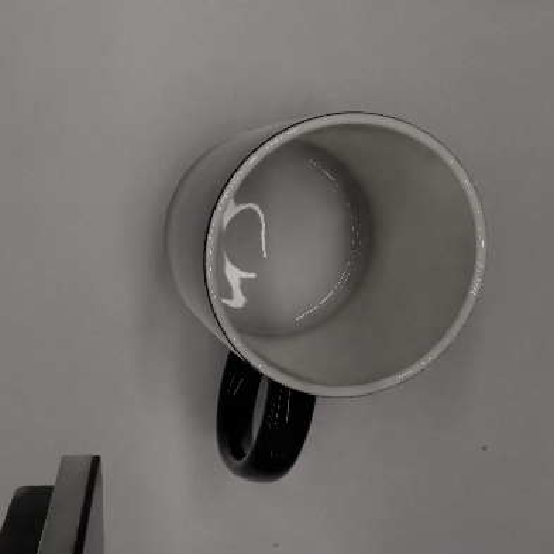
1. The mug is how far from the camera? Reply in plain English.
It's about 34.7cm away.
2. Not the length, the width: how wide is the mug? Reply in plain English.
Best guess: 8.5cm.
